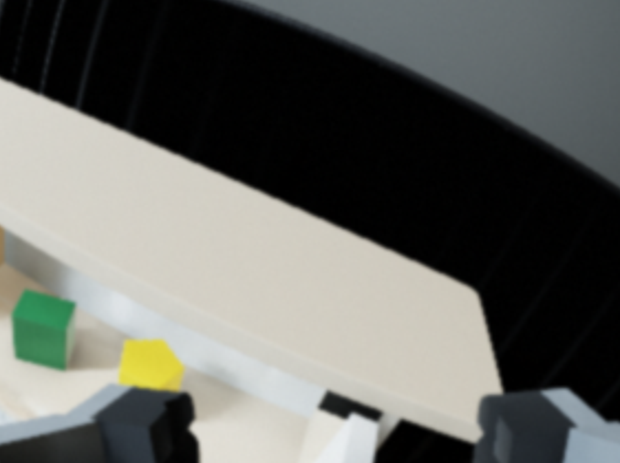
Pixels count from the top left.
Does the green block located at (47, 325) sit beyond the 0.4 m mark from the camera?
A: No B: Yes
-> A
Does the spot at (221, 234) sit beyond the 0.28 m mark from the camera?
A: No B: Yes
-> A
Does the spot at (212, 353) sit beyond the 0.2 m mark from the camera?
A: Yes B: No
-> A
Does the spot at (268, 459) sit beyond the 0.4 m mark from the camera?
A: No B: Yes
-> A
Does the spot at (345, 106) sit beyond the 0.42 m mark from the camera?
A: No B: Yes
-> B
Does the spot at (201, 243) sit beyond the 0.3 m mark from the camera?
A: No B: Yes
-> A
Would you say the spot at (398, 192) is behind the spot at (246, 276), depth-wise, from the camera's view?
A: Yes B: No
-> A
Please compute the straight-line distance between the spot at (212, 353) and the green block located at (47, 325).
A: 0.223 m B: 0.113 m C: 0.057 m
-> B
